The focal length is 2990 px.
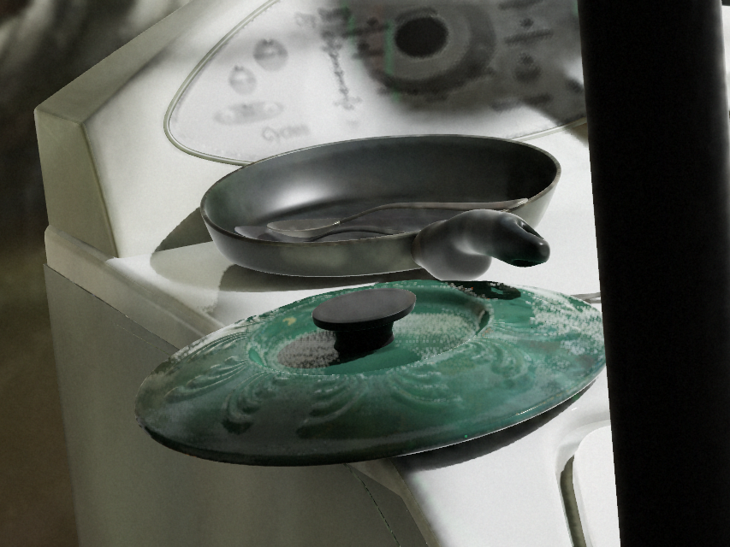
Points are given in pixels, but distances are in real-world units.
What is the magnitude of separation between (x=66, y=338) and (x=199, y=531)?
0.233m

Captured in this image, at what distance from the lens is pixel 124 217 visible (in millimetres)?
1785

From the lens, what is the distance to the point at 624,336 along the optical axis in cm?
73.7

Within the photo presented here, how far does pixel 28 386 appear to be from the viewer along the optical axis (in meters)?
2.122

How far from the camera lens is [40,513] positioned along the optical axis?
7.034 ft

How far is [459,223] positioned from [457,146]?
24.5 cm

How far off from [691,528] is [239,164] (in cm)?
109.2

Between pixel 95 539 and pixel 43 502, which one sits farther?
pixel 43 502

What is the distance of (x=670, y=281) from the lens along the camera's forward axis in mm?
727

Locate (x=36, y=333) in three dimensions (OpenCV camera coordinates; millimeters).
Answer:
(-233, 43, 2118)

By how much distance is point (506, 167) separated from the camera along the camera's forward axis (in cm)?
179.6

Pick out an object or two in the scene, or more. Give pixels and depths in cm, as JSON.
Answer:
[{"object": "green pot lid", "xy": [277, 371], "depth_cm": 144.9}, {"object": "spoon", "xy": [297, 226], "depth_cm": 174.8}]

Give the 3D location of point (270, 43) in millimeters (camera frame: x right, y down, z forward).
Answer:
(-58, -143, 1846)

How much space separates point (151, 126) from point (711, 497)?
1095 millimetres

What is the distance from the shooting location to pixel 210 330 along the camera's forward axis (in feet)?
5.294

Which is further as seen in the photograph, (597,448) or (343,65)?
(343,65)

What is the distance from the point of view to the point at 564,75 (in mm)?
1900

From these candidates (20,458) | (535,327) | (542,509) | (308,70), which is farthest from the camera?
(20,458)
